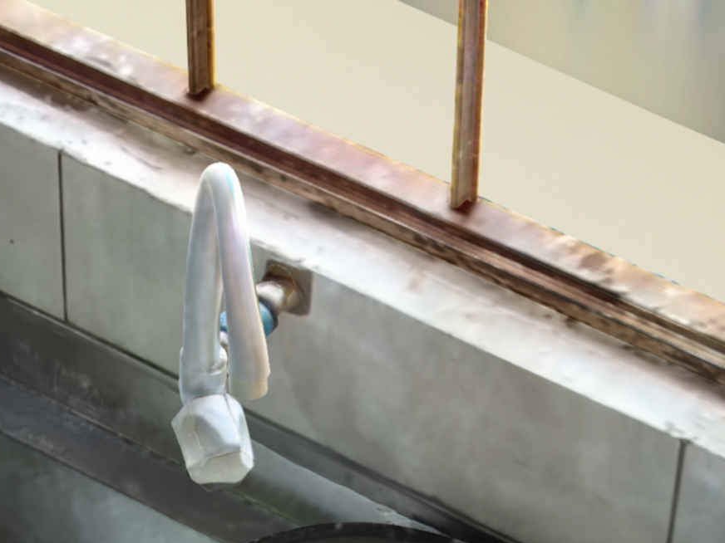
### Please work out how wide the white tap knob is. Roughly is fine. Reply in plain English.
Just about 4 centimetres.

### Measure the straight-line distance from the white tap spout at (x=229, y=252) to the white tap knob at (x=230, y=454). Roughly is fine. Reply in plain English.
approx 20 centimetres

